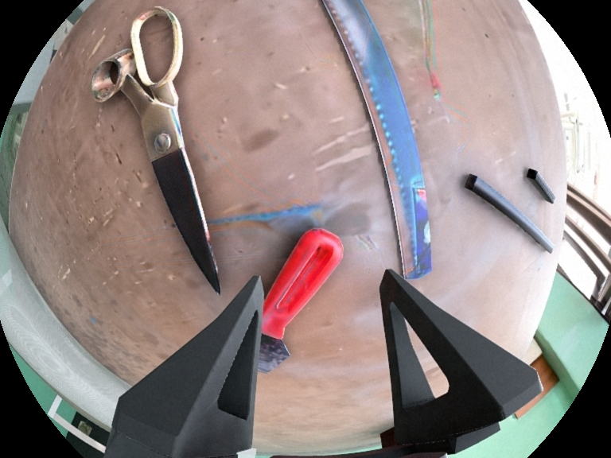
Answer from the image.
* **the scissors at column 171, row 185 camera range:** 116mm
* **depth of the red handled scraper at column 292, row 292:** 150mm
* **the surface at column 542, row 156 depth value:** 114mm
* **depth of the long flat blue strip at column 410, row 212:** 137mm
